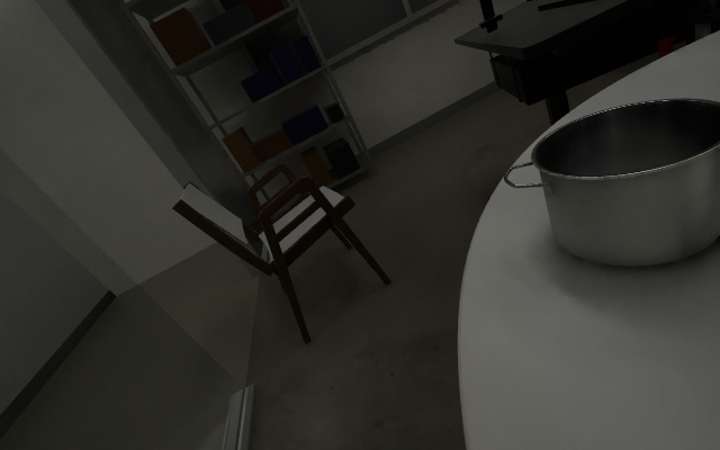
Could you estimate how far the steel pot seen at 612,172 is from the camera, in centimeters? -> The camera is separated from the steel pot seen at 612,172 by 24.8 centimetres.
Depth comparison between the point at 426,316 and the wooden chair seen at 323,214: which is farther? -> Of the point at 426,316 and the wooden chair seen at 323,214, the more distant from the viewpoint is the wooden chair seen at 323,214.
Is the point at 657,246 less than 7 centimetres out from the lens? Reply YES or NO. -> NO
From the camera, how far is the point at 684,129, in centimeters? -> The estimated depth of the point at 684,129 from the camera is 20.2 centimetres.
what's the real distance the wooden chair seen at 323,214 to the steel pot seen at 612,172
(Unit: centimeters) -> The actual distance between the wooden chair seen at 323,214 and the steel pot seen at 612,172 is close to 125.2 centimetres.
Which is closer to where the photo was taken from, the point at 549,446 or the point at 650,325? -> Of the point at 549,446 and the point at 650,325, the lower depth value goes to the point at 549,446.
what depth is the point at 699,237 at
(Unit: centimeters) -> The camera's distance to the point at 699,237 comes out to 17.8 centimetres.
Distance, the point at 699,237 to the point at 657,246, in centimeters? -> The actual distance between the point at 699,237 and the point at 657,246 is close to 2.1 centimetres.
